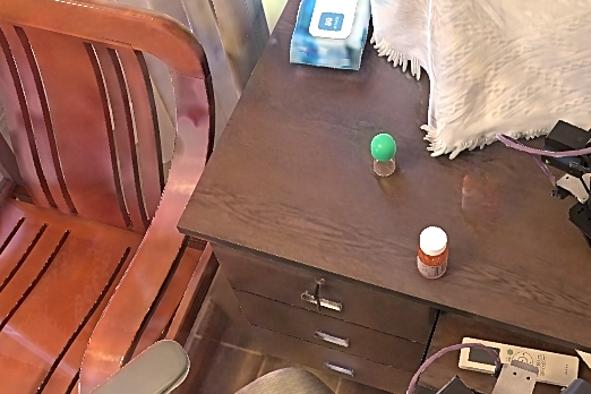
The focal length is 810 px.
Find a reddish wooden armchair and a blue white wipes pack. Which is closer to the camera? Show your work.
Reddish wooden armchair: at (20, 348), depth ≈ 167.0 cm
Blue white wipes pack: at (327, 35), depth ≈ 145.5 cm
Depths: 145.5 < 167.0
Closer to the camera: blue white wipes pack
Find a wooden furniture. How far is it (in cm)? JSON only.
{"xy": [391, 378], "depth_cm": 181.1}
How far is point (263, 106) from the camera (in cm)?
144.2
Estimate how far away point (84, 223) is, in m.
1.864
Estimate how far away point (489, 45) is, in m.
1.230
